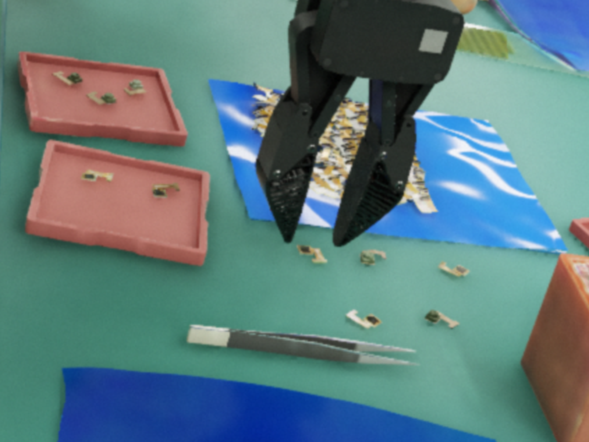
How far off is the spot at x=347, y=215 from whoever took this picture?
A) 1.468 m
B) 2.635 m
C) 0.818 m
C)
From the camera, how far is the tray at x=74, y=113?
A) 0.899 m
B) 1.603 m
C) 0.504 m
A)
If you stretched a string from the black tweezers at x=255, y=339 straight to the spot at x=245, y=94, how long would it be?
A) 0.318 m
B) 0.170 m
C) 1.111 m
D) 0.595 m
A)
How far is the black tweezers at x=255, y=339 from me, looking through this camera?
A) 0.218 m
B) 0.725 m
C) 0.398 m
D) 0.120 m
B)
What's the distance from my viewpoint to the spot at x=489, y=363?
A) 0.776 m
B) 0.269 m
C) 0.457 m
A)
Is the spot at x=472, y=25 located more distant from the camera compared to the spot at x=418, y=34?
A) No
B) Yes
B)
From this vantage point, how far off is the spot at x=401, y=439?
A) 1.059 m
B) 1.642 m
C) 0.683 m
C)
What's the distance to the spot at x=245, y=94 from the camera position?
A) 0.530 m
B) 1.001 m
B)
